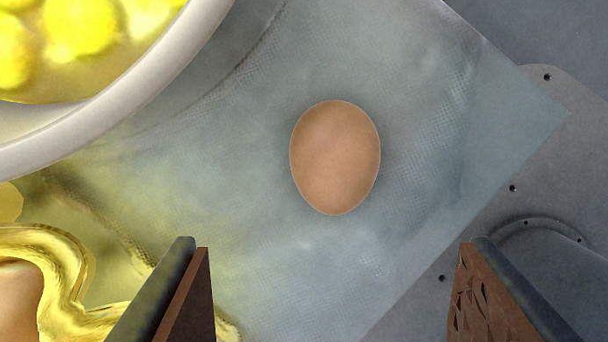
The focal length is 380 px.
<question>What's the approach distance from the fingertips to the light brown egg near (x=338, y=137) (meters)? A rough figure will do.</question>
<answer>I'd say 0.08 m.</answer>
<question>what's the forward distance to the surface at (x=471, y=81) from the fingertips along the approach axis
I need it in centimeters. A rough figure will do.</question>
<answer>Approximately 12 cm.</answer>
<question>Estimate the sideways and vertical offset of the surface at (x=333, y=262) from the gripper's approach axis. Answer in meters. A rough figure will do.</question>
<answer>The sideways and vertical offset from the gripper's axis to the surface at (x=333, y=262) is 0.01 m right and 0.07 m down.</answer>
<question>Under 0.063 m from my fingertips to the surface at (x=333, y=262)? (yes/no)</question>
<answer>No</answer>
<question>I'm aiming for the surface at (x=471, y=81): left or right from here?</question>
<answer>For the surface at (x=471, y=81), it's right.</answer>
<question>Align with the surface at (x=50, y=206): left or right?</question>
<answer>Looks like left.</answer>
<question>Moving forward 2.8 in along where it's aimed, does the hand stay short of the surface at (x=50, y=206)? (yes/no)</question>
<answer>Yes</answer>
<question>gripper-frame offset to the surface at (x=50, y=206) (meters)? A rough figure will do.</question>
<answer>You'd move 0.14 m left, 0.04 m down and 0.12 m forward.</answer>
